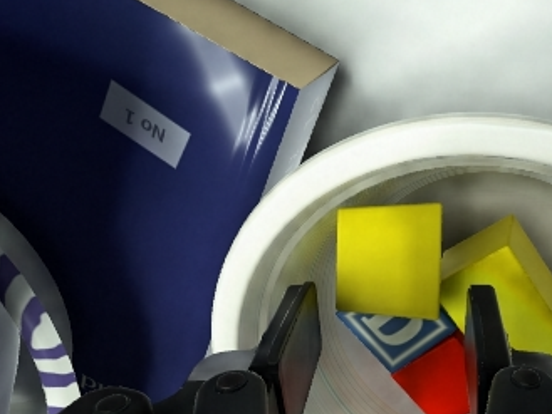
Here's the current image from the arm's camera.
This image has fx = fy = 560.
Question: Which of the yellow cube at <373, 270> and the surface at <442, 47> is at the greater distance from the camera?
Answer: surface at <442, 47>

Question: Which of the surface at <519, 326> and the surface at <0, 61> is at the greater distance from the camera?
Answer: surface at <0, 61>

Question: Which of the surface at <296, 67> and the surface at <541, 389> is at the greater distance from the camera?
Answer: surface at <296, 67>

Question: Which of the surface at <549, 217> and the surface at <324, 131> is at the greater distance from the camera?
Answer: surface at <324, 131>

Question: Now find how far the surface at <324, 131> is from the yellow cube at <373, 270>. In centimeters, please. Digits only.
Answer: 7.1

